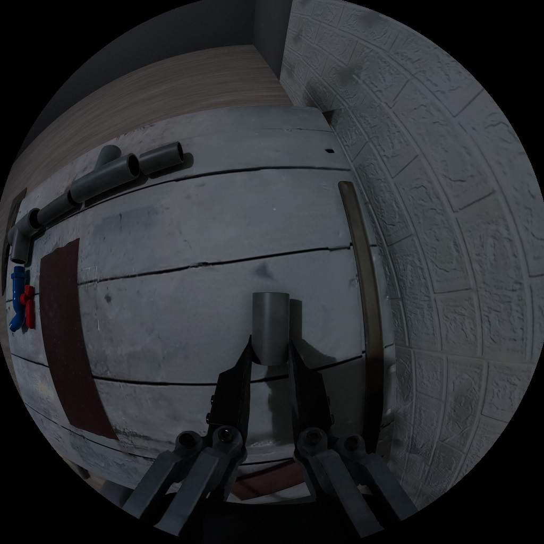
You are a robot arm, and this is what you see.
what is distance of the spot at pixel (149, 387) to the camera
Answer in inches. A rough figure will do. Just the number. 4
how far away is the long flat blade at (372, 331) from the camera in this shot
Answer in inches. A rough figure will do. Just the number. 5
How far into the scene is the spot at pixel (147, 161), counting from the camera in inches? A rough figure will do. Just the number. 5
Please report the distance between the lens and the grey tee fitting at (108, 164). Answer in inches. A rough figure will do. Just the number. 4
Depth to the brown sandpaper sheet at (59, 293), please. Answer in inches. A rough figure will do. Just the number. 4
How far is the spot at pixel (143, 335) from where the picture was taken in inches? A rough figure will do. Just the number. 5
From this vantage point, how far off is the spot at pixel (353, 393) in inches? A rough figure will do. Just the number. 5
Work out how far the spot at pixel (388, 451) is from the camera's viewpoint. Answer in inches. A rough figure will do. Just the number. 5
